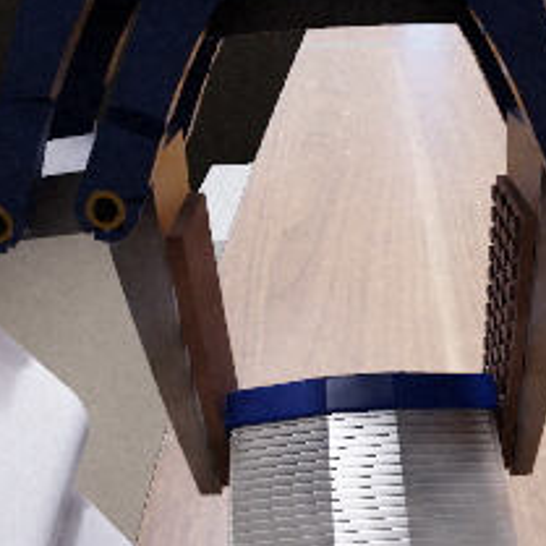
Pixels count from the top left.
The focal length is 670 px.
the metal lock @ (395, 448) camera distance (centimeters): 11
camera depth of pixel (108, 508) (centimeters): 131
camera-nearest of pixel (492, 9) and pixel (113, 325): pixel (492, 9)
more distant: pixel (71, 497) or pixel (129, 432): pixel (129, 432)
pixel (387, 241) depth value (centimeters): 35
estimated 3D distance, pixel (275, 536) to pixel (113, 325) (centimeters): 184
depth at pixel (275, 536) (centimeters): 10
